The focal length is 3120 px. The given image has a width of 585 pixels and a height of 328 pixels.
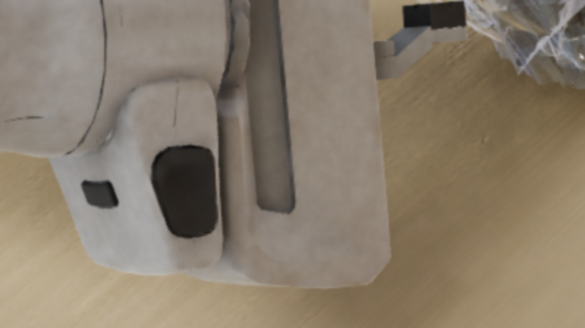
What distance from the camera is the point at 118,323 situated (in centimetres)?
120.5

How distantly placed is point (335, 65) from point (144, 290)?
6.71 inches

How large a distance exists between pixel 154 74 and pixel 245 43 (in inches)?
1.71

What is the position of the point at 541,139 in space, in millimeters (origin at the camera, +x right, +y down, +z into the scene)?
(96, -9, 1197)

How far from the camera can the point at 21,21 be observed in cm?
100.1

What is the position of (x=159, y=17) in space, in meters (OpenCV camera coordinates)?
(-0.043, -0.048, 1.023)

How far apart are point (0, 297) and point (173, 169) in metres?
0.237

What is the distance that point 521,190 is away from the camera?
1173 millimetres

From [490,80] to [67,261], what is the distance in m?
0.185

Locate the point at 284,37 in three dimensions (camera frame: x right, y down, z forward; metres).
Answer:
(-0.003, -0.044, 1.078)

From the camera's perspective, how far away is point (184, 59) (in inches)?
40.59

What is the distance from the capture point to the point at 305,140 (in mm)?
1083

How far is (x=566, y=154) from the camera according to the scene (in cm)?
118.2

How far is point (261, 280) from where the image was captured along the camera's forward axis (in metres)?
1.069

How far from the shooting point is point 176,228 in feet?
3.410

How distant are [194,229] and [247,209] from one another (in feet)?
0.093

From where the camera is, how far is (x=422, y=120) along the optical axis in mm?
1243
